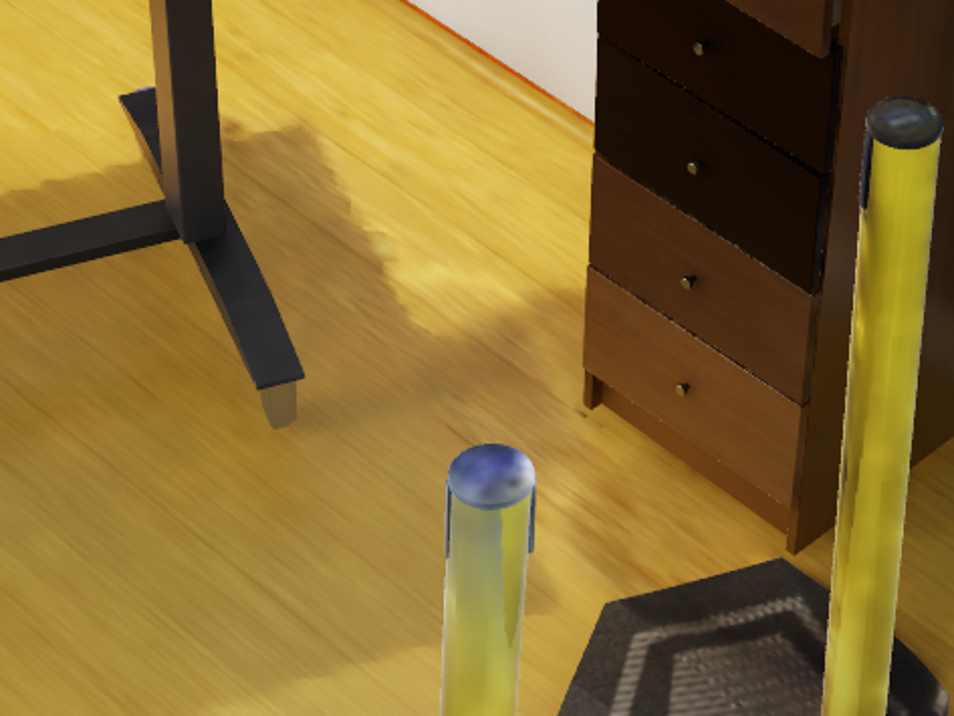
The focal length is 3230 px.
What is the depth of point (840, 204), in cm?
362.0
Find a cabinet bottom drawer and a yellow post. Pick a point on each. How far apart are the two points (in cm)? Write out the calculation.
Cabinet bottom drawer: at (670, 372), depth ≈ 395.5 cm
Yellow post: at (894, 323), depth ≈ 313.2 cm
Difference across the image ≈ 22.6 cm
Depth difference = 395.5 - 313.2 = 82.3 cm
Distance = √(difference across the image² + depth difference²) = √(22.6² + 82.3²) = 85.3 cm
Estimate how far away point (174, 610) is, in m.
3.87
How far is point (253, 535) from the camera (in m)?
3.97
